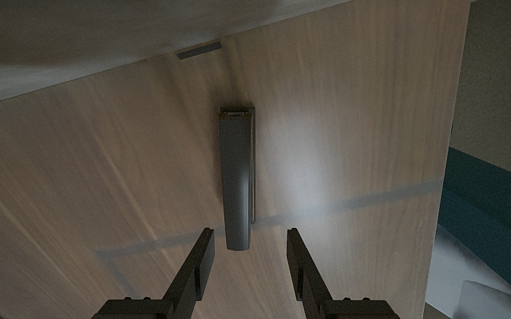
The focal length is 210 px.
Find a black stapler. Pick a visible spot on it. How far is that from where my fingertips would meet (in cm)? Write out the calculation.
Where the fingertips would meet: pixel (250, 242), depth ≈ 15.5 cm
Black stapler: pixel (235, 209), depth ≈ 20.8 cm
Forward = object depth - fingertip depth = 20.8 - 15.5 = 5.3 cm
Right of the fingertips ≈ -1.6 cm
Down from the fingertips ≈ -1.2 cm
Total distance = sqrt(forward^2 + right^2 + down^2) = sqrt(5.3^2 + (-1.6)^2 + (-1.2)^2) = 5.7 cm
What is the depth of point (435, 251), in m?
0.591
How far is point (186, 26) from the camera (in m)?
0.129
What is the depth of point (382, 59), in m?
0.202
